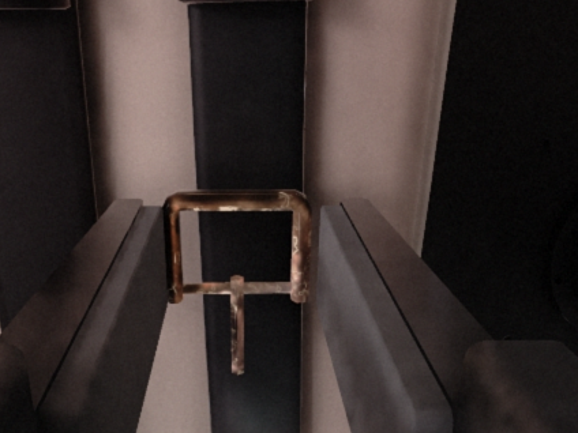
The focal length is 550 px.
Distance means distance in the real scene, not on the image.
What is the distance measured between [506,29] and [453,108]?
0.235 ft

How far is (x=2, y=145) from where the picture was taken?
0.095m

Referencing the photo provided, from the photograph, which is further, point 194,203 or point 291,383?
point 291,383

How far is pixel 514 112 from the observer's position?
483 millimetres

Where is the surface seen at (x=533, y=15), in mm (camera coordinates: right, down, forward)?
(193, -160, 458)

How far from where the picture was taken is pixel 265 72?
0.095 m

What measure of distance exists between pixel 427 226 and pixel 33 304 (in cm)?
48.3

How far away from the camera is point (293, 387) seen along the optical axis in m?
0.118

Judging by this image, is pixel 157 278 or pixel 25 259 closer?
pixel 157 278

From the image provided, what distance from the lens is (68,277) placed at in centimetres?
5.8

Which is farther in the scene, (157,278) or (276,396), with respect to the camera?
(276,396)

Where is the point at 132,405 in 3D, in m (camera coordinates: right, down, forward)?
(-0.017, 0.021, 0.059)

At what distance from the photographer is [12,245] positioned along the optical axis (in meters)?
0.102

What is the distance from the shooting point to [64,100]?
3.67 inches

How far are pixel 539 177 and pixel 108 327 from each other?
20.24 inches

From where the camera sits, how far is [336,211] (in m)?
0.083

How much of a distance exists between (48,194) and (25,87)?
0.064 ft
